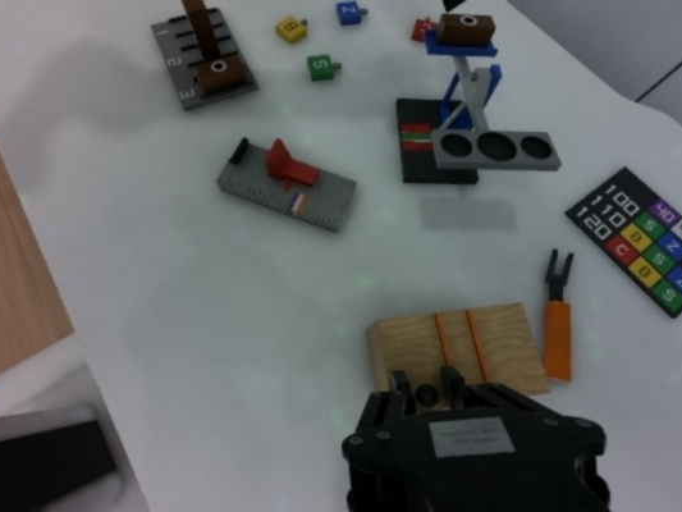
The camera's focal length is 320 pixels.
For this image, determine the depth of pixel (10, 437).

approx. 39.2cm

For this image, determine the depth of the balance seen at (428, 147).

approx. 30.9cm

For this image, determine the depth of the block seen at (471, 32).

approx. 27.4cm

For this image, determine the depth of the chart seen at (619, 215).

approx. 30.3cm

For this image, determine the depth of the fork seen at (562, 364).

approx. 24.4cm

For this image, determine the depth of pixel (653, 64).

approx. 34.9cm

